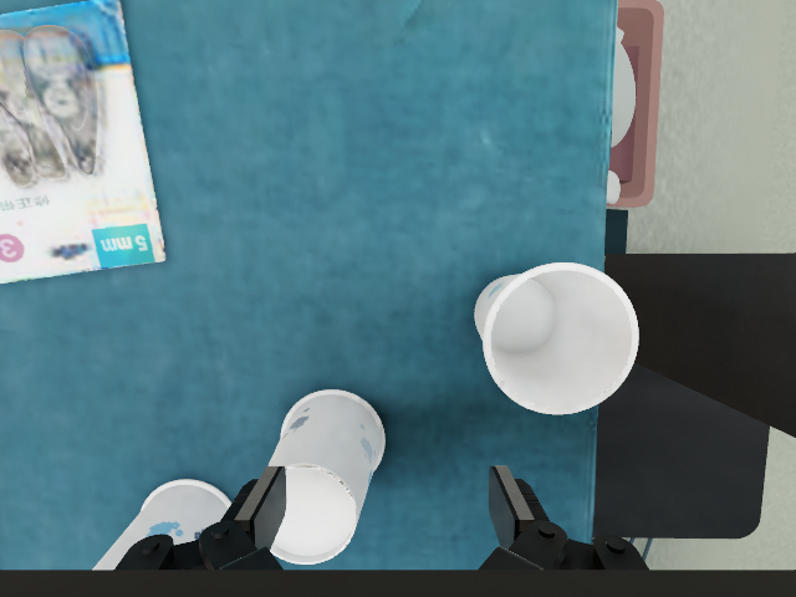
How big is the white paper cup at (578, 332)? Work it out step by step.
Physical size ≈ 7.3 cm
Edges: (486, 360), (635, 315)
Size in pixels = √((635 - 486)² + (360 - 315)²) = 156 px
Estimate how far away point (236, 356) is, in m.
0.29
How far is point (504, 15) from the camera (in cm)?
26.0
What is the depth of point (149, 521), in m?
0.26
